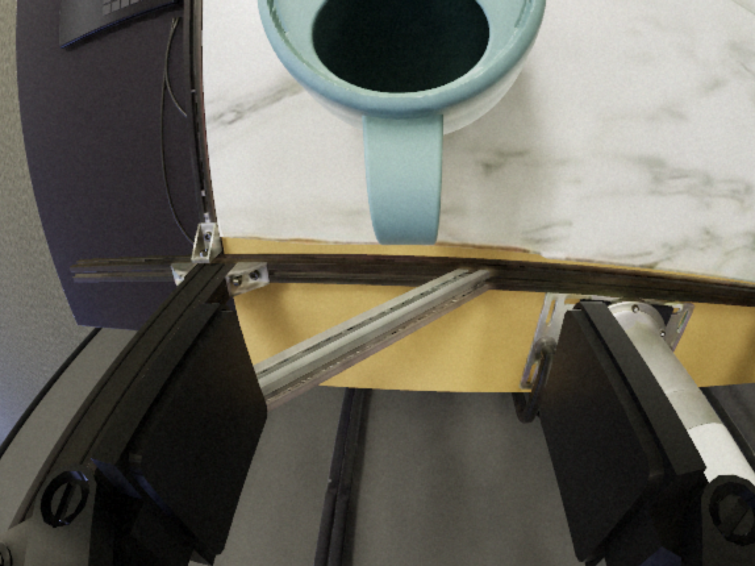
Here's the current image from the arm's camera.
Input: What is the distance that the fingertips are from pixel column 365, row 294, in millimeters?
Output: about 269 millimeters
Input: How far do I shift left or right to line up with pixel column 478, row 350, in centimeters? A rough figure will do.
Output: 6 centimeters to the right
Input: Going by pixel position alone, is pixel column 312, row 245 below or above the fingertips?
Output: above
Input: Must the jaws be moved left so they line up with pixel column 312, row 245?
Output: yes
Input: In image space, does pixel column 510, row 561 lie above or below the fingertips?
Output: below
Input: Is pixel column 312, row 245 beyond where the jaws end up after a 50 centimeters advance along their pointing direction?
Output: no
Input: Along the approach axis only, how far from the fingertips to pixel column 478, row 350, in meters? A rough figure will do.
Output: about 0.24 meters
